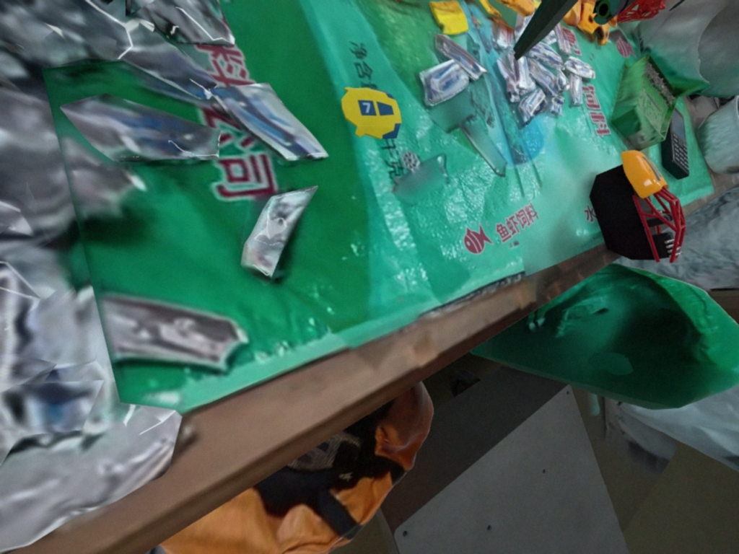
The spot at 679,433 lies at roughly 41.8 inches from the camera.
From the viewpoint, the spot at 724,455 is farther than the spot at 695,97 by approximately 20.6 inches.
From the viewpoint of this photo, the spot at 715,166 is 16.2 inches away.
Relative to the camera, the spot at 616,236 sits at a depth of 9.8 inches.
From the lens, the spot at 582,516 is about 21.1 inches away.
